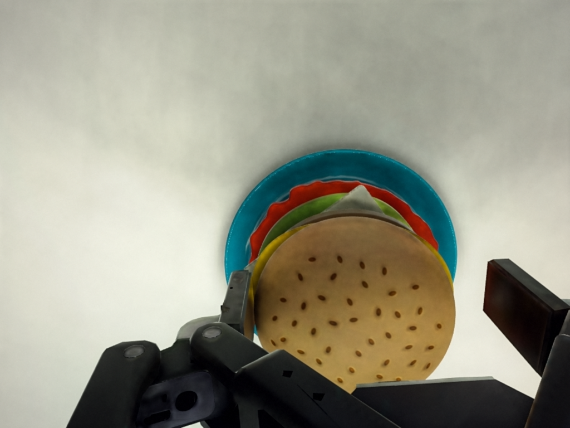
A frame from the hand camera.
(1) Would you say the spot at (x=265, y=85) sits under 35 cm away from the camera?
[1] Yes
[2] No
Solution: [1] Yes
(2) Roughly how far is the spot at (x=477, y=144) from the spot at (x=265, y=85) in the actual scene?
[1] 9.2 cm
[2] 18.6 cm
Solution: [1] 9.2 cm
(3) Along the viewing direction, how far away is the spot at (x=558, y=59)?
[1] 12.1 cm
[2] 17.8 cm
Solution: [2] 17.8 cm
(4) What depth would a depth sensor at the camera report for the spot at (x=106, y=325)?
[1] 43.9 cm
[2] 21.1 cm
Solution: [2] 21.1 cm
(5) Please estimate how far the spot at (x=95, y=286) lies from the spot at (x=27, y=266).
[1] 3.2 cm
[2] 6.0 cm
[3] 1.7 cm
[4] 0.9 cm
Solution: [1] 3.2 cm
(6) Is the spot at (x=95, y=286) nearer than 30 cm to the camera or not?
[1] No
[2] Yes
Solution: [2] Yes
